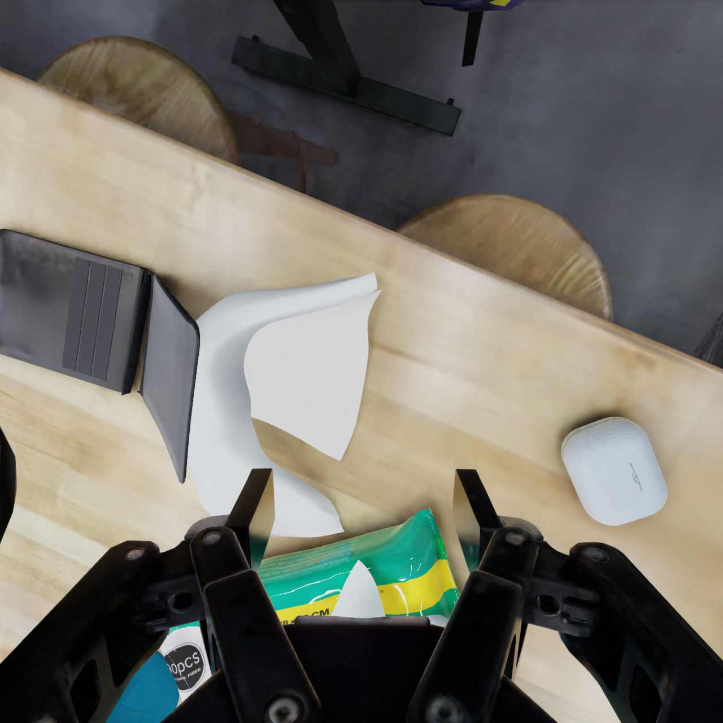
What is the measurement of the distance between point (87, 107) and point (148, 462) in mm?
247

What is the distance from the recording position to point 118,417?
1.100ft

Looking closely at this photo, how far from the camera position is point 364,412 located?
1.002ft

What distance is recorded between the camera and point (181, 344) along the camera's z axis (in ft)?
0.77

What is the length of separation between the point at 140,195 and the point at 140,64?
0.43 m

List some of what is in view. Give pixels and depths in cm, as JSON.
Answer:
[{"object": "white earbud case", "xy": [607, 490], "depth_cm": 26.1}, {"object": "flat case", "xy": [103, 313], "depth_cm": 31.2}]

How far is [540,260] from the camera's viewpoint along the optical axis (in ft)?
1.86

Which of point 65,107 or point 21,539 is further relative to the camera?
point 21,539

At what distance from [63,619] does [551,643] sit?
337 mm

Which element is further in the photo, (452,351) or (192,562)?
(452,351)

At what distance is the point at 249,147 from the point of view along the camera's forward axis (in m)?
0.75

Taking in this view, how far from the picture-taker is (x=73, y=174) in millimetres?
300

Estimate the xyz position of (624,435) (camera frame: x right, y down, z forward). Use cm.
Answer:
(15.0, 4.2, 25.5)

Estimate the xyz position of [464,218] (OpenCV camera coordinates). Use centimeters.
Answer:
(13.0, -18.2, 56.9)

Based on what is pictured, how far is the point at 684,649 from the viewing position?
0.287 ft

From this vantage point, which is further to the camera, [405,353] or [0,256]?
[0,256]

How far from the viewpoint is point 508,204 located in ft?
1.83

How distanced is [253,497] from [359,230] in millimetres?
187
